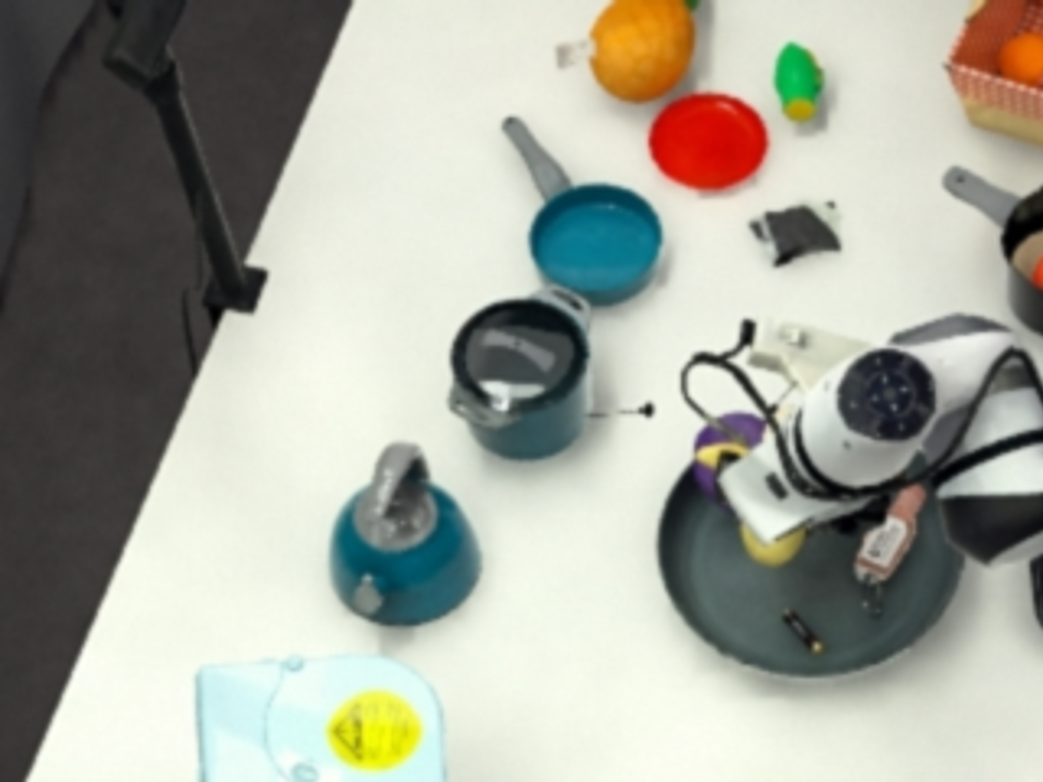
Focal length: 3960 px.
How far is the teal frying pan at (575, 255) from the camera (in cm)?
338.3
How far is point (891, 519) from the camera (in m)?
3.22
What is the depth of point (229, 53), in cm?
442.9
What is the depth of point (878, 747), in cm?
315.6
